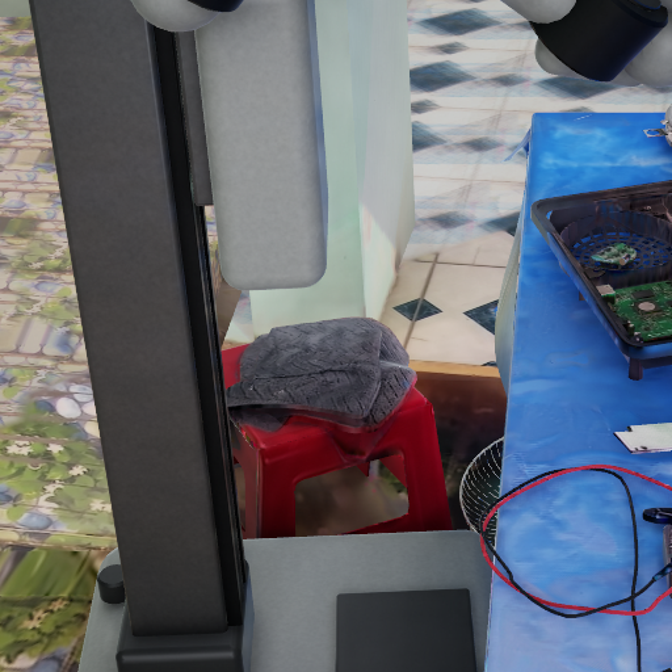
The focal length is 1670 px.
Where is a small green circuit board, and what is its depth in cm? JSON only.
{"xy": [616, 255], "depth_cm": 162.8}
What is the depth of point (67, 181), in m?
1.45
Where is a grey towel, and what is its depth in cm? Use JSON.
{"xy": [322, 390], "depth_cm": 206.5}
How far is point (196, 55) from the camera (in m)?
1.38
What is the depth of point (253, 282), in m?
1.46
